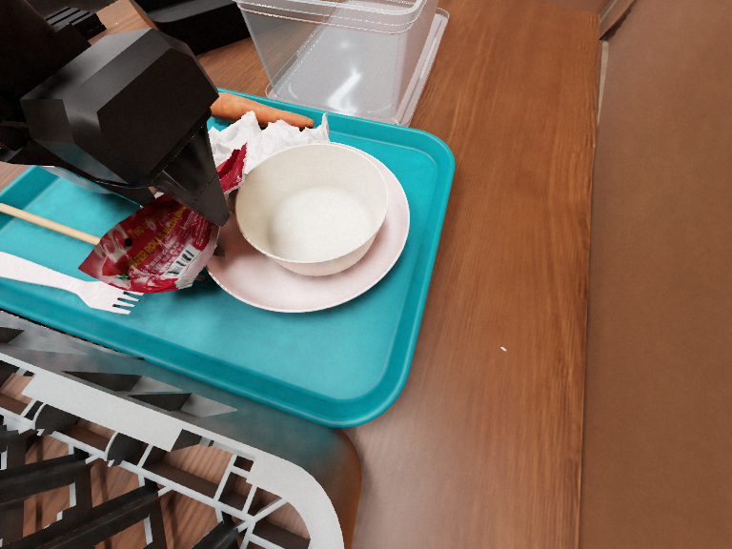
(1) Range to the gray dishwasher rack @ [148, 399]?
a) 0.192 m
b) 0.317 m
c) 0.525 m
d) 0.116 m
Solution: d
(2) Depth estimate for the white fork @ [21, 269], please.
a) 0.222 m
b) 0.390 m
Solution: a
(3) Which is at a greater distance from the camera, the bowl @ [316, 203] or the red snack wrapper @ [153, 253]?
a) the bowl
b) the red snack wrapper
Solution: a
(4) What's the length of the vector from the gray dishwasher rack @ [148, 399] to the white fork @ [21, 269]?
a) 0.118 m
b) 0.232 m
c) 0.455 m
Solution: b
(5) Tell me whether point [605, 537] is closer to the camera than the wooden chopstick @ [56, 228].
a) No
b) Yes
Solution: b
